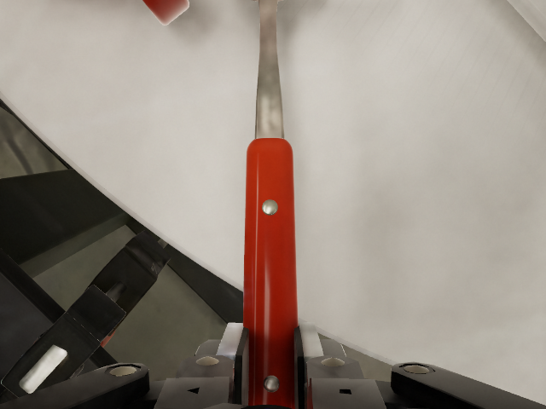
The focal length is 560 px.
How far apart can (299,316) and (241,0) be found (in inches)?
5.16

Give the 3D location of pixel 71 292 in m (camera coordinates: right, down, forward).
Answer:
(-0.357, 0.156, 0.998)

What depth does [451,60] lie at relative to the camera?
0.23 meters

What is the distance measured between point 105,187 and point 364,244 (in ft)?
0.36

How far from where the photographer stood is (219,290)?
92.8cm

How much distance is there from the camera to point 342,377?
121 millimetres

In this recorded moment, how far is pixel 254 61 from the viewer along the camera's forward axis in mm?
227

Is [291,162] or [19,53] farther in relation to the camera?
[19,53]

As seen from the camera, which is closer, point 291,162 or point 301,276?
point 291,162

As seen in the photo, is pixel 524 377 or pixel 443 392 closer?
pixel 443 392

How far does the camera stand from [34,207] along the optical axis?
1.652 ft

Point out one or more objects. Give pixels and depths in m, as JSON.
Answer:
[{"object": "spoon", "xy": [275, 189], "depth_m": 0.166}]

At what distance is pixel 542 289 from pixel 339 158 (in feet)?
0.33

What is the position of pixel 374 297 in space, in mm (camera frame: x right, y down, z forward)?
(43, 39, 236)

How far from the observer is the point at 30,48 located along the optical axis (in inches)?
8.85

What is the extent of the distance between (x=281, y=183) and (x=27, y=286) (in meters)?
0.13

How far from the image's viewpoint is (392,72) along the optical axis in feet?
0.75

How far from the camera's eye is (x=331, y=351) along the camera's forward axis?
0.15m
